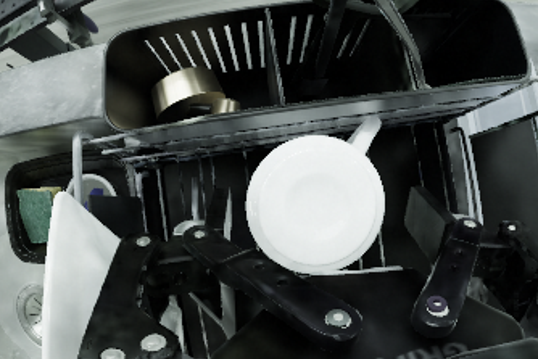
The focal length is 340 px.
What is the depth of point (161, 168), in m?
0.309
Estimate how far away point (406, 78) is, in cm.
17.0
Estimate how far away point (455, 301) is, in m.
0.067
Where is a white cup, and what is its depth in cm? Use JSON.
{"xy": [311, 203], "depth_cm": 15.2}
